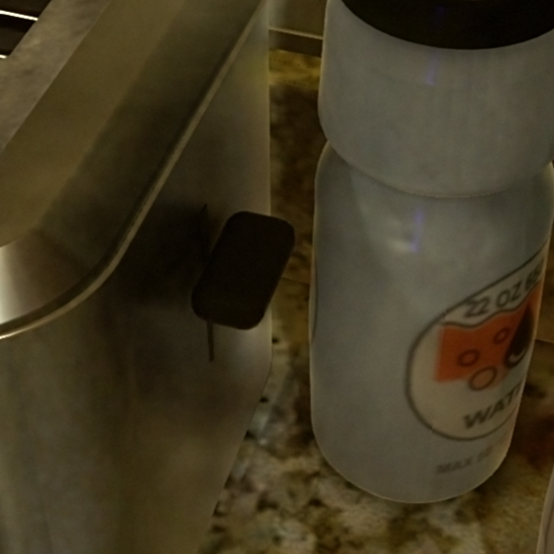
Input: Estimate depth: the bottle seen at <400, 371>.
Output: 17.4 inches
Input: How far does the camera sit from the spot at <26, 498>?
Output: 13.8 inches
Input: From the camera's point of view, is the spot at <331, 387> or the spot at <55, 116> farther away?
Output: The spot at <331, 387>
